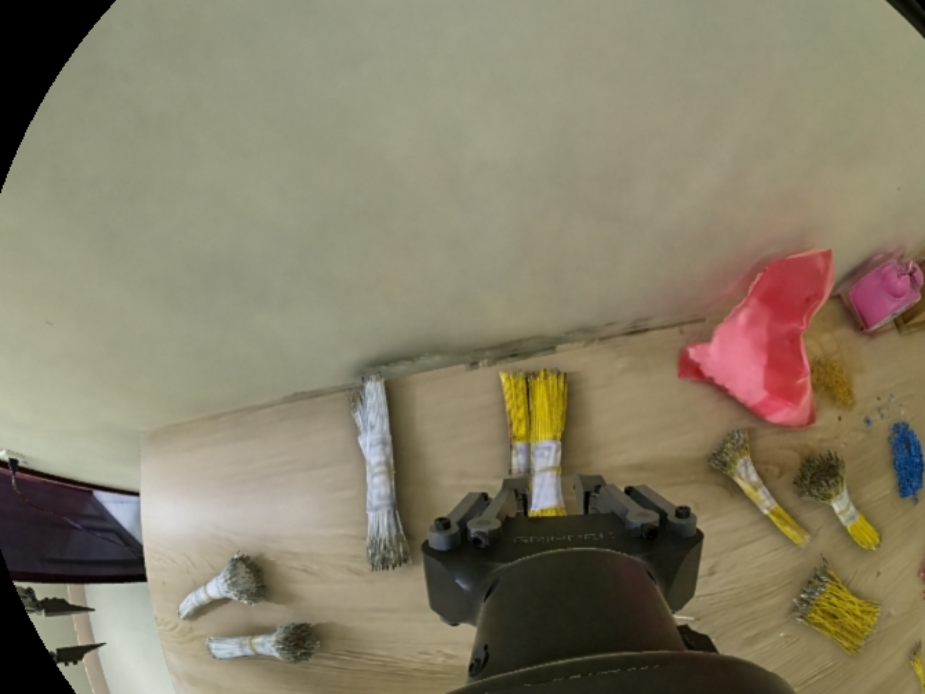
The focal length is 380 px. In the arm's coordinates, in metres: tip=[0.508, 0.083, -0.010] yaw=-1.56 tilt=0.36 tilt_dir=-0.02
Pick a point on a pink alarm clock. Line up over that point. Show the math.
Pink alarm clock: pixel (895, 287)
Going straight down, the gripper lands at: (548, 477)
Gap right in the picture ~ 0.354 m
Gap up in the picture ~ 0.130 m
Picture right, in the arm's axes = (cos(yaw), sin(yaw)) = (cos(-1.56), sin(-1.56)) = (0.011, -1.000)
Picture up, in the arm's axes = (-sin(yaw), cos(yaw)) = (1.000, 0.011)
Move = gap right * picture right + gap up * picture up = 0.354 * (0.011, -1.000) + 0.130 * (1.000, 0.011) = (0.134, -0.353) m
Target = tip + move = (0.508, 0.083) + (0.134, -0.353) = (0.642, -0.270) m
Length of the move = sqrt(0.134**2 + (-0.353)**2) = 0.378 m
Lined up to begin with (within 0.02 m)? 0.378 >= 0.02, so no
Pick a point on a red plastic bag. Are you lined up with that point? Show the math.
Red plastic bag: pixel (749, 338)
Going straight down, the gripper lands at: (548, 477)
Gap right in the picture ~ 0.164 m
Gap up in the picture ~ 0.091 m
Picture right, in the arm's axes = (cos(yaw), sin(yaw)) = (cos(-1.56), sin(-1.56)) = (0.011, -1.000)
Picture up, in the arm's axes = (-sin(yaw), cos(yaw)) = (1.000, 0.011)
Move = gap right * picture right + gap up * picture up = 0.164 * (0.011, -1.000) + 0.091 * (1.000, 0.011) = (0.093, -0.163) m
Target = tip + move = (0.508, 0.083) + (0.093, -0.163) = (0.601, -0.080) m
Length of the move = sqrt(0.093**2 + (-0.163)**2) = 0.188 m
Lined up (within 0.02 m)? 0.188 >= 0.02, so no
